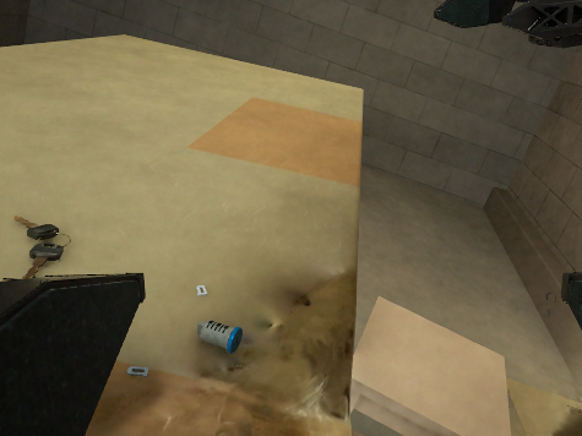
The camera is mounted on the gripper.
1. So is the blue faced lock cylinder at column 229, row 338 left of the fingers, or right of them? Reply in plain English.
In this image, the blue faced lock cylinder at column 229, row 338 sits on the gripper's left.
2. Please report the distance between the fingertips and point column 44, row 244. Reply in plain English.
The distance separating point column 44, row 244 from the fingertips is 359 mm.
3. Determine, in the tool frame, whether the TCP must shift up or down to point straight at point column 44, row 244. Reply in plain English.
In the gripper's frame, pointing straight at point column 44, row 244 requires the gripper to move down.
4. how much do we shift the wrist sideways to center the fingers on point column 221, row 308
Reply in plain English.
The horizontal offset in the image from the tool tip to point column 221, row 308 is 86 mm to the left.
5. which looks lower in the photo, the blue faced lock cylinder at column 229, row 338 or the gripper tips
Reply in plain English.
The blue faced lock cylinder at column 229, row 338 is lower in the photo.
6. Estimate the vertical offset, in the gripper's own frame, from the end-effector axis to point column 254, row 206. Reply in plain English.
The gripper's vertical error to point column 254, row 206, expressed in its own frame, is 114 mm down.
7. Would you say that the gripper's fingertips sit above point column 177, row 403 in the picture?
Yes.
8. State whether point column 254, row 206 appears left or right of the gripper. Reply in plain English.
With respect to the fingers, point column 254, row 206 is located on the left.
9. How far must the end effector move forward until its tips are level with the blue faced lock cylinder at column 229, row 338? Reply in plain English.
The fingertips would draw level with the blue faced lock cylinder at column 229, row 338 after a forward move of 187 mm.
